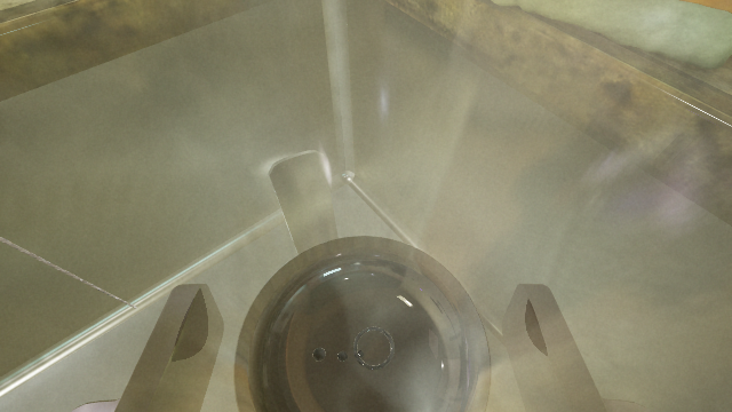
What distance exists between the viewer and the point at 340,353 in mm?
124

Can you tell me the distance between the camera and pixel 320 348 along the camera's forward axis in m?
0.125

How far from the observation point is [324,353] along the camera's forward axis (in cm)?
12.4

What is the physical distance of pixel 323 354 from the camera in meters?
0.124

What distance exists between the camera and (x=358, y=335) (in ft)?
0.418

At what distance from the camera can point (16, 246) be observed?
0.140 feet

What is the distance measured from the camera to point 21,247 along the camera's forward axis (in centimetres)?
4.3

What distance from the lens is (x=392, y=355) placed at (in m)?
0.124

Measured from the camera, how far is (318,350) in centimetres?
12.4
